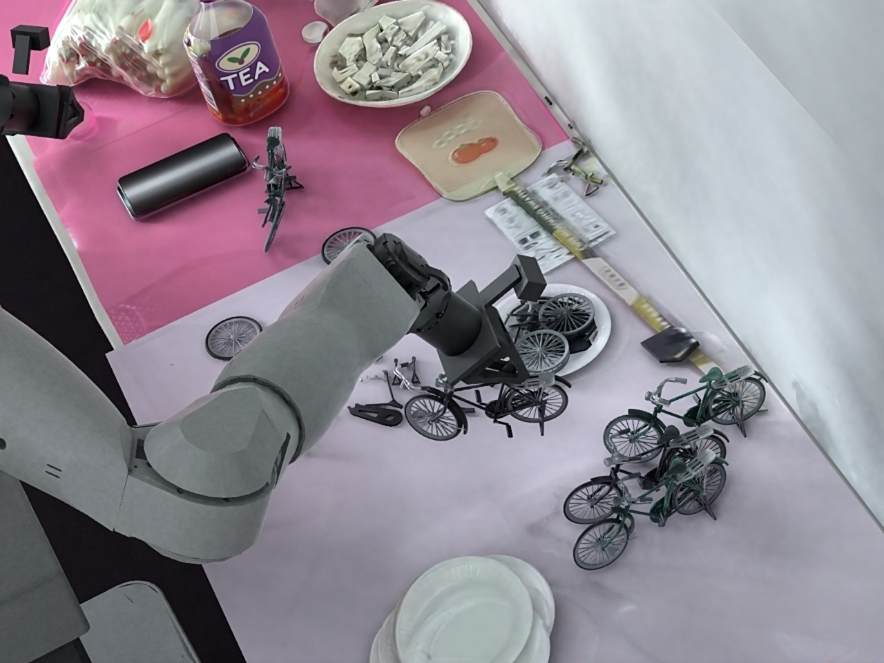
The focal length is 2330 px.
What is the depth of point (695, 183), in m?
2.481
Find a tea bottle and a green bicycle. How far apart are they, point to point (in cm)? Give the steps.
Tea bottle: at (244, 85), depth ≈ 293.9 cm
Green bicycle: at (692, 420), depth ≈ 245.3 cm
Offset in the image plane ≈ 65.3 cm
Depth offset = 293.9 − 245.3 = 48.6 cm
Total distance = √(offset in the image plane² + depth offset²) = √(65.3² + 48.6²) = 81.4 cm
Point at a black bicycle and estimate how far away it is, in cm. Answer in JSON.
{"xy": [610, 480], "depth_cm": 237.9}
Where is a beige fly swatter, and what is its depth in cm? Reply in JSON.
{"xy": [478, 156], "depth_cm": 286.3}
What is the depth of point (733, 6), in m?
2.126
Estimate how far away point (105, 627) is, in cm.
309.7
